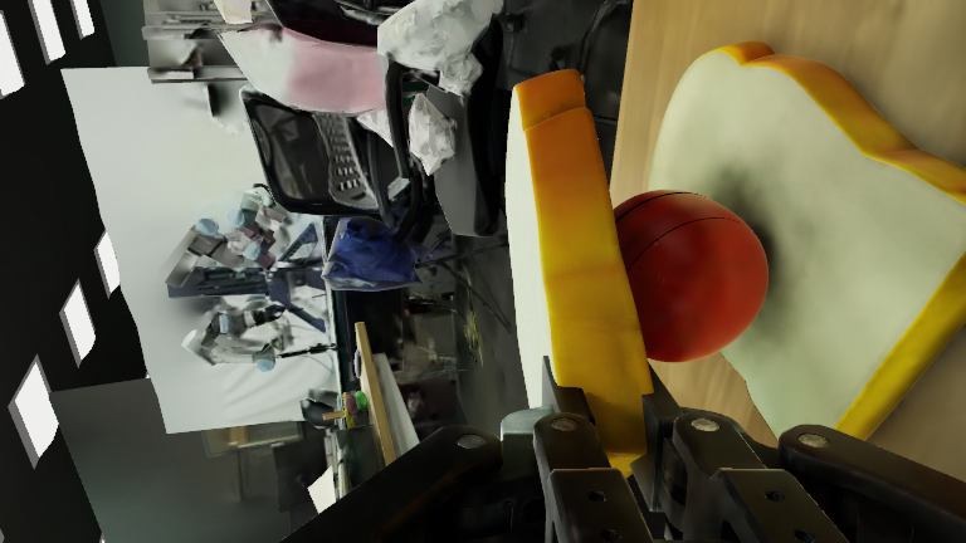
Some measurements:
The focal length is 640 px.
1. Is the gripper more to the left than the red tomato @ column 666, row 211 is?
Yes.
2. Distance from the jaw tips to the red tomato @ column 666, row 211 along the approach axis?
45mm.
